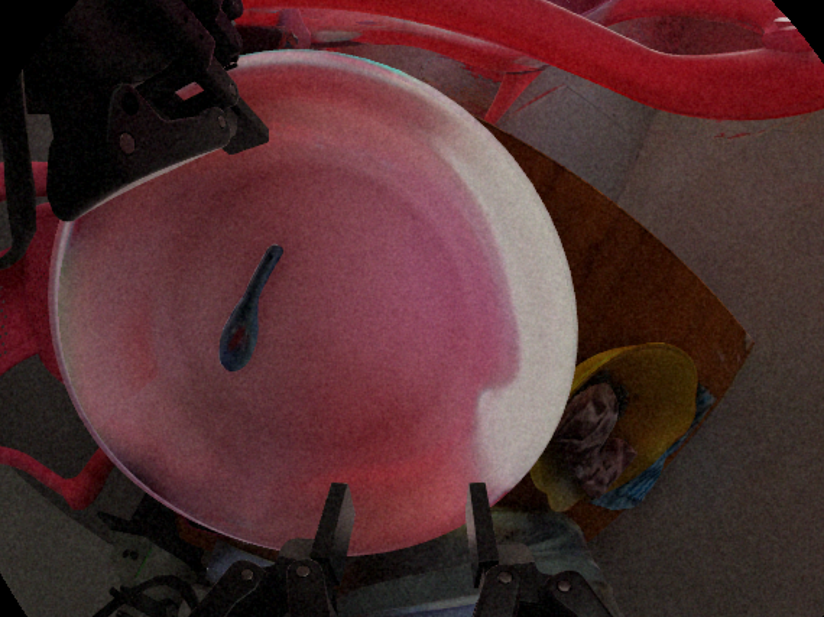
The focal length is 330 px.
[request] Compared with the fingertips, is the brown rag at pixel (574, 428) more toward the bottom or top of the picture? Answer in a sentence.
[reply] The brown rag at pixel (574, 428) is nearer the top of the picture than the fingertips.
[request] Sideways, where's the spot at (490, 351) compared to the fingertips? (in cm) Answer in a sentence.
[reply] Centering the tool tip on the spot at (490, 351) calls for a sideways translation of 5.1 cm right.
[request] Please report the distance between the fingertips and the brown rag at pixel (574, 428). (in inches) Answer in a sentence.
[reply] Measured from the fingertips, the brown rag at pixel (574, 428) is 6.9 in away.
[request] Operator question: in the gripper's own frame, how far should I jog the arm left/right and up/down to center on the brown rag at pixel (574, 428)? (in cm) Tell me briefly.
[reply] Move 12.9 cm right and 4.9 cm down.
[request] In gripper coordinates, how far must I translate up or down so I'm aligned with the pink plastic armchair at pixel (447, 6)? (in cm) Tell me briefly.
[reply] You'd move 22.6 cm up.
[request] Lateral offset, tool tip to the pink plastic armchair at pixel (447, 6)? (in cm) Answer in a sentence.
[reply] Seen from the wrist camera, the pink plastic armchair at pixel (447, 6) is offset from the fingertips by 1.8 cm right.
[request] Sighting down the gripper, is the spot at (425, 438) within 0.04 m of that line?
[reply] no
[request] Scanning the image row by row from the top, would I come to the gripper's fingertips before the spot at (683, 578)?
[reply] Yes.
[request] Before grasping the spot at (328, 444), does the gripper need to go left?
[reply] yes
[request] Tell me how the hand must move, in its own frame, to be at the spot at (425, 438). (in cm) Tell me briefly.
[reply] Move 0.7 cm right, 6.7 cm down and 12.5 cm forward.
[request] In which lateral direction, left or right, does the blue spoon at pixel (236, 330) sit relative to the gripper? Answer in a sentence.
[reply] The side of the gripper that the blue spoon at pixel (236, 330) is on is the left.
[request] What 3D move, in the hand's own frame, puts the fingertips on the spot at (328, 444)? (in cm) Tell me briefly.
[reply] Move 8.5 cm left, 9.4 cm down and 14.6 cm forward.
